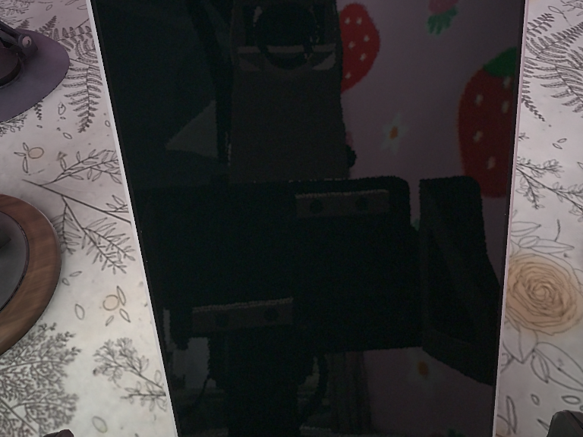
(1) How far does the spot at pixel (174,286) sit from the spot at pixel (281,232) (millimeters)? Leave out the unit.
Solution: 23
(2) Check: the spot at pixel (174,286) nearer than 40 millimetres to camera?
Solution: No.
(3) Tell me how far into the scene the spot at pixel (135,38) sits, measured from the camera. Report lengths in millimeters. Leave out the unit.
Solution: 81
